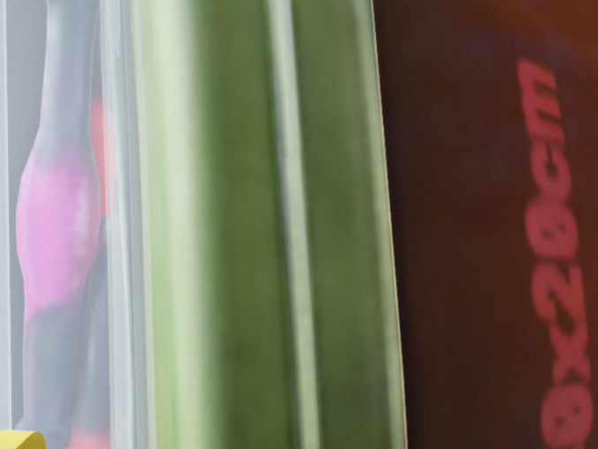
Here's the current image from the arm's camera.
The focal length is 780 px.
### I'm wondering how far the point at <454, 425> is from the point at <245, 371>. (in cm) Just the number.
5.9

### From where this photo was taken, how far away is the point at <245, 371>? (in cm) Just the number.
10.5

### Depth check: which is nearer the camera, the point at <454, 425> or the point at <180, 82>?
point at <180, 82>

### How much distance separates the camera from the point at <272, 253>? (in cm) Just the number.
11.1

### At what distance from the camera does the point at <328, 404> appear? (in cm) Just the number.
10.8

